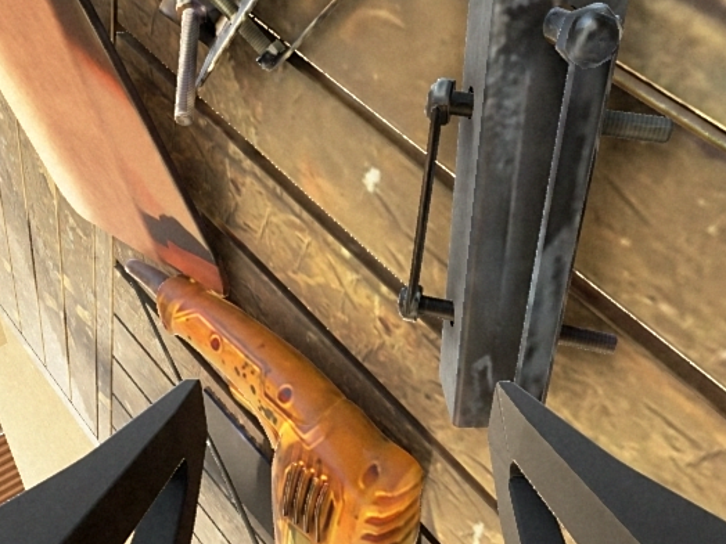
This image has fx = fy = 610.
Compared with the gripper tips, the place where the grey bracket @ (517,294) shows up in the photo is higher.
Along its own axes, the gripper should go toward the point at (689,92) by 9 cm right and 4 cm up.
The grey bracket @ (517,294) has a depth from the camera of 19 cm.
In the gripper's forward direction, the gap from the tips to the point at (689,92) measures 8 cm.
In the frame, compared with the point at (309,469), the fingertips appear higher.
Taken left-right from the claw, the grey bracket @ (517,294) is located 5 cm right.
